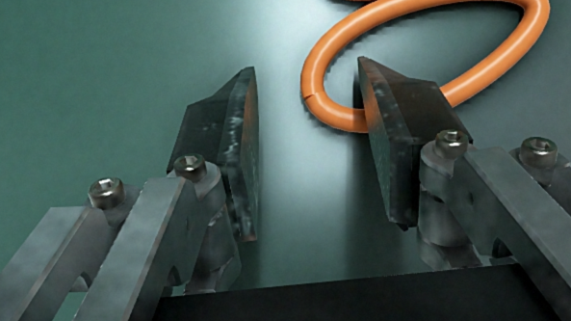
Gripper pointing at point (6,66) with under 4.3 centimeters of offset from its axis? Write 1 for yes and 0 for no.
0
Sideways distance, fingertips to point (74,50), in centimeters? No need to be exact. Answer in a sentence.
The lateral shift required before the jaws line up with point (74,50) is 7 centimeters to the left.
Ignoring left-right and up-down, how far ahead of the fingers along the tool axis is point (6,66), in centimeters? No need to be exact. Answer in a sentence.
The approach depth from the fingertips to point (6,66) is about 1 centimeter.
